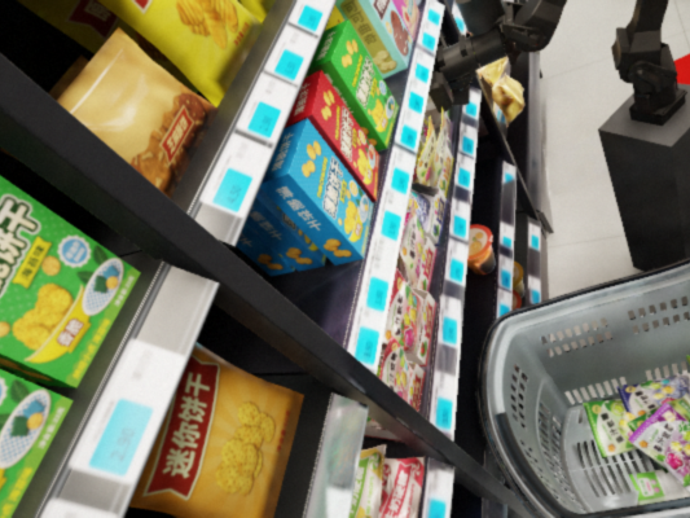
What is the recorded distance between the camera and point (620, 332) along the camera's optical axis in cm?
89.8

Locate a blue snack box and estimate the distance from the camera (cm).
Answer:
(298, 163), 49.7 cm

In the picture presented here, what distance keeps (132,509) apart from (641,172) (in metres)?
1.02

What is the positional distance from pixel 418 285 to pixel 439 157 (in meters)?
0.23

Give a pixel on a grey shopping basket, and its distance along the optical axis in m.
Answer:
[584, 368], 0.976 m

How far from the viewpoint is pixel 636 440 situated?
95.5cm

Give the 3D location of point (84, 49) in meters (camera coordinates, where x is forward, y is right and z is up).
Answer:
(0.684, -0.376, 0.302)

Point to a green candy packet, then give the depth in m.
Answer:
(607, 420), 1.017 m

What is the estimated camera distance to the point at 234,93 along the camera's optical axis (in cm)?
46.0

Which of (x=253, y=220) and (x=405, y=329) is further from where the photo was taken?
(x=405, y=329)

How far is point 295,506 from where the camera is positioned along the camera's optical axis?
0.43m

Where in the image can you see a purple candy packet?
(681,457)

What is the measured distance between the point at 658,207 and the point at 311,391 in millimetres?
862

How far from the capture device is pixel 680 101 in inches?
33.92

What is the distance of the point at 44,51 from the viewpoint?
63.4 cm

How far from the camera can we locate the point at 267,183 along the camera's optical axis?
495 millimetres

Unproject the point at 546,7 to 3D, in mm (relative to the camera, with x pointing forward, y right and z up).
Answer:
(760, 316, 394)

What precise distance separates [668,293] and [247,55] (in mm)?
772

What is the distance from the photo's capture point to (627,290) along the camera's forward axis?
840 mm

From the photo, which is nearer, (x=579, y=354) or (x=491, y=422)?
(x=491, y=422)

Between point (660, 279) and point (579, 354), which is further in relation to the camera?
point (579, 354)
